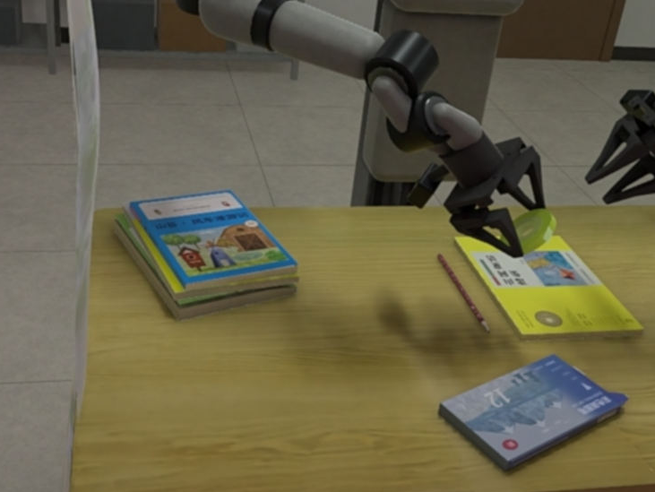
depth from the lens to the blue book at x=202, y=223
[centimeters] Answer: The estimated depth of the blue book at x=202, y=223 from the camera is 117.5 cm.
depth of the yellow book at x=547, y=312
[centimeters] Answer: The estimated depth of the yellow book at x=547, y=312 from the camera is 114.0 cm.
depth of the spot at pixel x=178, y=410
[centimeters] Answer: The estimated depth of the spot at pixel x=178, y=410 from the camera is 91.6 cm.
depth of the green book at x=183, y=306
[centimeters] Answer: The estimated depth of the green book at x=183, y=306 from the camera is 105.0 cm.
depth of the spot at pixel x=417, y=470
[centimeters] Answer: The estimated depth of the spot at pixel x=417, y=470 from the camera is 88.2 cm.
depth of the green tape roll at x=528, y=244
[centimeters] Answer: The estimated depth of the green tape roll at x=528, y=244 from the camera is 98.3 cm.
